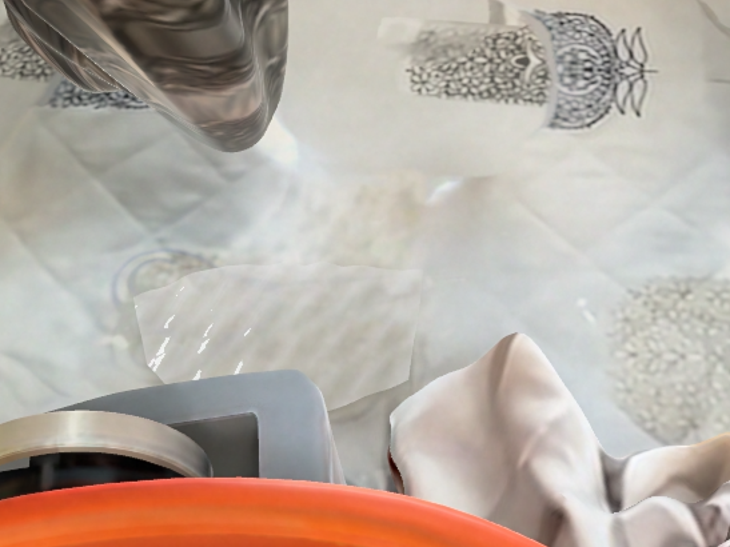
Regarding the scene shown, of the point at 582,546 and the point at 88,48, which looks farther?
the point at 582,546

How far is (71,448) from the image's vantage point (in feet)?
1.313

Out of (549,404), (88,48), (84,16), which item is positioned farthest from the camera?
(549,404)

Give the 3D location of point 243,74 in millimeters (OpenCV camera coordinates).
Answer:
(-35, -58, 384)

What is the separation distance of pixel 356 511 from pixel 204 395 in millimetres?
84

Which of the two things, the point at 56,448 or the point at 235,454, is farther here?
the point at 235,454

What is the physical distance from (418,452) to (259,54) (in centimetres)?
16.3

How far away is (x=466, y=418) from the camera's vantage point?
0.494m

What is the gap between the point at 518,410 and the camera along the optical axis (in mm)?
479

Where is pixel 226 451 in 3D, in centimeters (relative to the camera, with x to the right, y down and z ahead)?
(-4.8, 6.1, 45.3)

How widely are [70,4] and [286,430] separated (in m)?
0.150

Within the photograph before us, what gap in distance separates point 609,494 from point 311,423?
0.406 ft

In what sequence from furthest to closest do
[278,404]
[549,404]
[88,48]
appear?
[549,404]
[278,404]
[88,48]

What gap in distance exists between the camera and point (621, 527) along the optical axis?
0.458 m

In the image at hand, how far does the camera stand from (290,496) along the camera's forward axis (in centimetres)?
38.2

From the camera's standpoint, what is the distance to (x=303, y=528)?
379 mm

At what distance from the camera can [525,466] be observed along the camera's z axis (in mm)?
467

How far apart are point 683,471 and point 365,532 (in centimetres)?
16.3

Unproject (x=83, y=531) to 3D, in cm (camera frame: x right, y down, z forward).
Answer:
(-8.1, 7.4, 38.0)

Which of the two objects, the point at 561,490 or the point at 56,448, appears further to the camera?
the point at 561,490

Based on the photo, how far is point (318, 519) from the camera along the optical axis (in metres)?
0.378

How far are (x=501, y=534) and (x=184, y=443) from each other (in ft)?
0.358

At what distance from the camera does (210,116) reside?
40.6 centimetres
